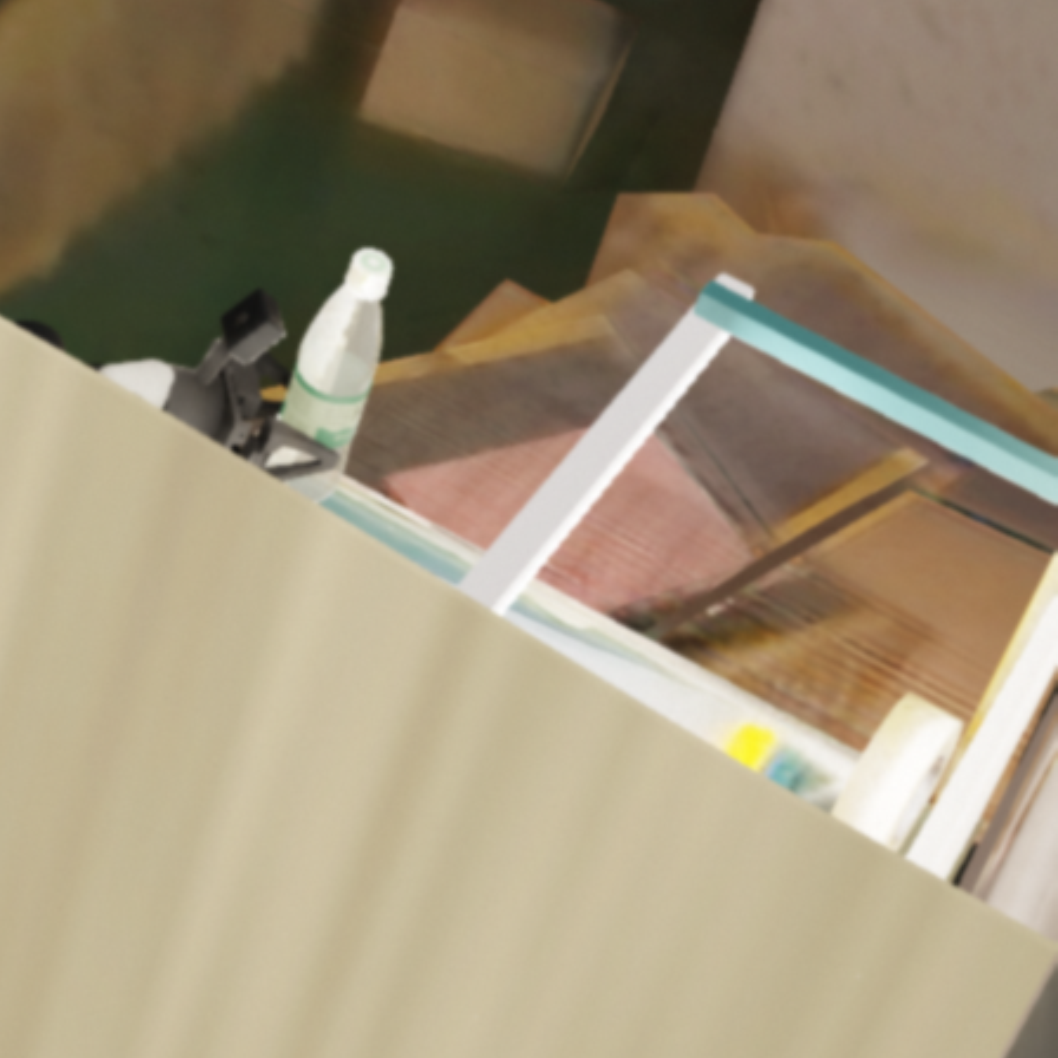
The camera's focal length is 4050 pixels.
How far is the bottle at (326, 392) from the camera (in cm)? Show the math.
Physical size: about 5.8 cm
Endpoints: (290, 380), (363, 404)
Size in the image = sqrt((363 - 290)^2 + (404 - 380)^2) = 77 px
Distance from the camera = focal length * physical size / size in the image = 4050 * 5.8 / 77 = 305.1 cm
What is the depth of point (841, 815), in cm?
296.5
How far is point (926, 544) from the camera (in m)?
3.745
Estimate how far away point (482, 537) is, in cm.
353.4
